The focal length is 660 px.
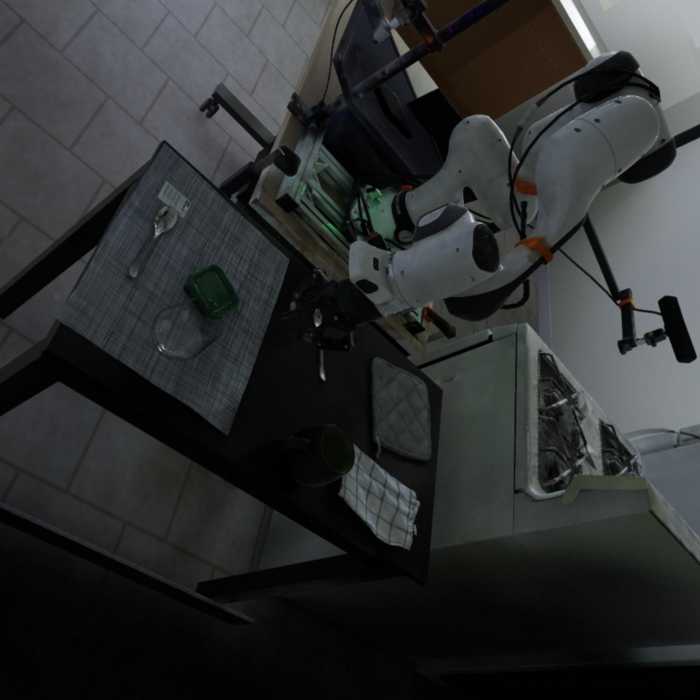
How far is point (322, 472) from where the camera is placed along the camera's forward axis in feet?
3.672

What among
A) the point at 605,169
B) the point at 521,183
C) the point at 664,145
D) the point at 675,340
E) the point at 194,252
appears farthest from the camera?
the point at 675,340

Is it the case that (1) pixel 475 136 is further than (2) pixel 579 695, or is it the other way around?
(2) pixel 579 695

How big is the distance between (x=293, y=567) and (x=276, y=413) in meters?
0.563

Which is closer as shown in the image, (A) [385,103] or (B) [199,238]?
(B) [199,238]

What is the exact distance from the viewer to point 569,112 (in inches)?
47.25

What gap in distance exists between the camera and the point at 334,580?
59.25 inches

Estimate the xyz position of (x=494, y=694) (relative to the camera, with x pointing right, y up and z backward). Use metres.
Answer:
(0.509, -1.213, -2.321)

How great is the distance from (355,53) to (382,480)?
3.411 feet

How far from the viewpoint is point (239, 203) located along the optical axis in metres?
2.262

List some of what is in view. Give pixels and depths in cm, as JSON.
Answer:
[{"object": "silver spoon", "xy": [165, 215], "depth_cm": 115.3}, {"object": "grey quilted pot holder", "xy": [397, 425], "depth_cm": 147.2}, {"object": "white checked cloth", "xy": [390, 508], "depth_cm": 133.4}, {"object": "glass cup", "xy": [197, 318], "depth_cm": 107.7}, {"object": "black mug", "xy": [329, 447], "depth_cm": 121.6}]

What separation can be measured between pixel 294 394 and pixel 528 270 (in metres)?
0.505

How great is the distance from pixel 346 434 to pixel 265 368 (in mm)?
199

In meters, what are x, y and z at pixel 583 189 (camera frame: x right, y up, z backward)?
(0.346, 0.237, -0.975)

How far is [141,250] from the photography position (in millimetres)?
1094

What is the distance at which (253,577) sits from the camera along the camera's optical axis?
167.7cm

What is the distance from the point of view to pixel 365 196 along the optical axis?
1603 mm

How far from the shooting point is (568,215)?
38.95 inches
